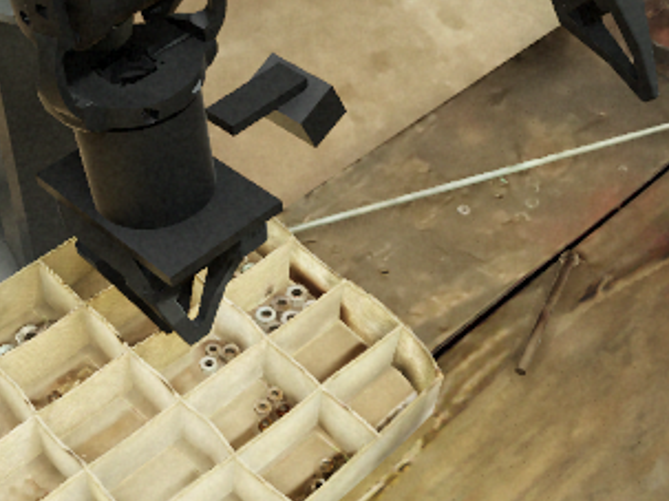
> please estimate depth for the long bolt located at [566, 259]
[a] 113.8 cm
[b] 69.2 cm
b
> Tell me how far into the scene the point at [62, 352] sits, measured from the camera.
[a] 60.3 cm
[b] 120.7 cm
a
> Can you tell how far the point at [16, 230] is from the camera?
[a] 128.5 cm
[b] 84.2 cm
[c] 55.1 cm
a
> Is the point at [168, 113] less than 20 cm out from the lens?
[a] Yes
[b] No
b
